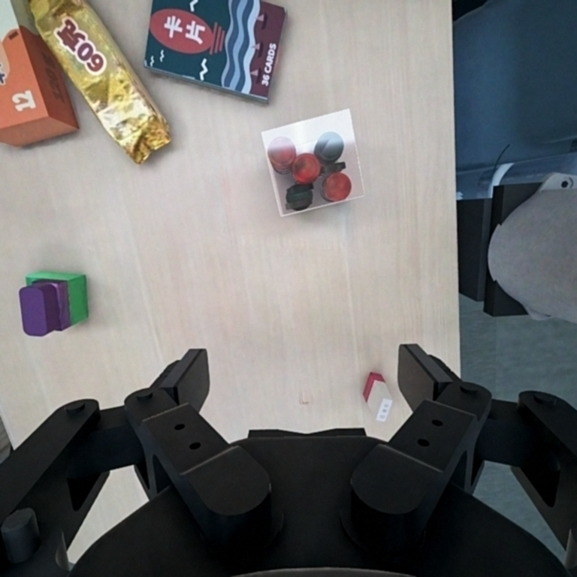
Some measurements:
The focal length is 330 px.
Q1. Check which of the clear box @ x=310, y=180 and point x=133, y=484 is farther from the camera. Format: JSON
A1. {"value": "point x=133, y=484"}

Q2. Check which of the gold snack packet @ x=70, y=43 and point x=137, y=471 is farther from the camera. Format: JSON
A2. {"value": "gold snack packet @ x=70, y=43"}

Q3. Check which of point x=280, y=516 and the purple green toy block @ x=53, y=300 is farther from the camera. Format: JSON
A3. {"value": "purple green toy block @ x=53, y=300"}

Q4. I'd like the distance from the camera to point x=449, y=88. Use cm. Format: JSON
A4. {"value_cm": 39.6}

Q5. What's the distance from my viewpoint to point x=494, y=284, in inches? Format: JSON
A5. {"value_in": 17.0}

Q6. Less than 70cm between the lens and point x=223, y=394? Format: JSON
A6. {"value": true}

